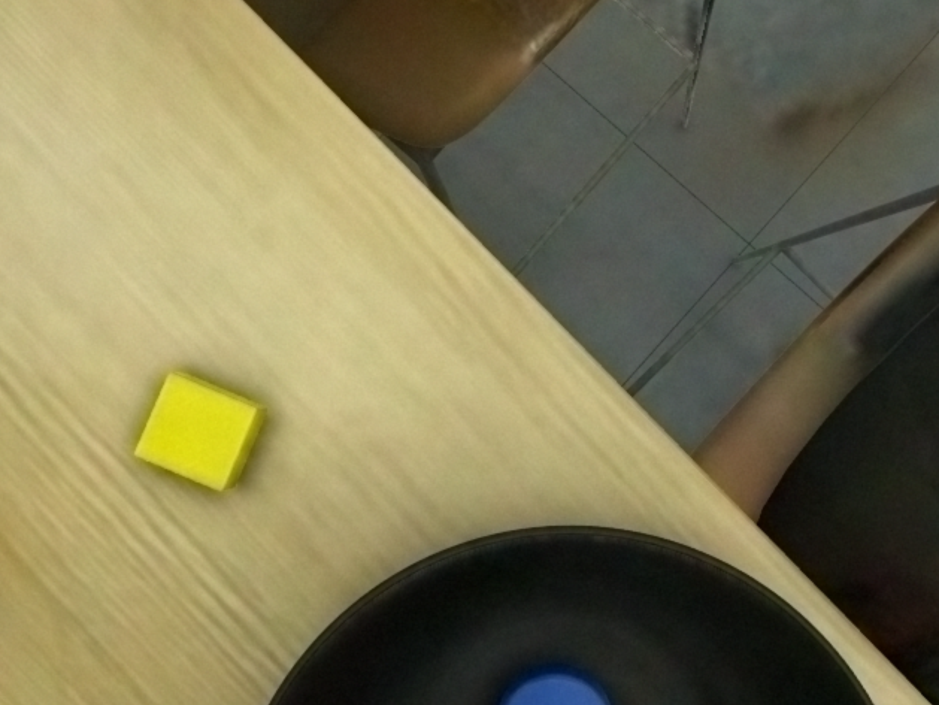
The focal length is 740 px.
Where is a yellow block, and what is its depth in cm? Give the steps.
Pixel: (215, 454)
Edge pixels: (152, 410), (248, 451)
Span in pixels = √((248 − 152)² + (451 − 410)²) = 104 px
Actual span ≈ 3.3 cm
Depth = focal length × actual span ÷ span in pixels = 740 × 3.3 ÷ 104 = 23.5 cm
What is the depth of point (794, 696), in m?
0.22
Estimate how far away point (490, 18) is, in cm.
51.1
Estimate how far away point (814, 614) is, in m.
0.25
